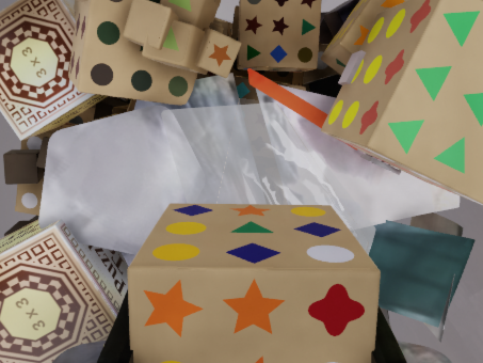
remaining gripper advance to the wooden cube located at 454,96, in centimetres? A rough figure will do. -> 2 cm
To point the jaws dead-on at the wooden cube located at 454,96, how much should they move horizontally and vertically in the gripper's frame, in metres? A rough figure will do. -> right by 0.07 m, then up by 0.06 m
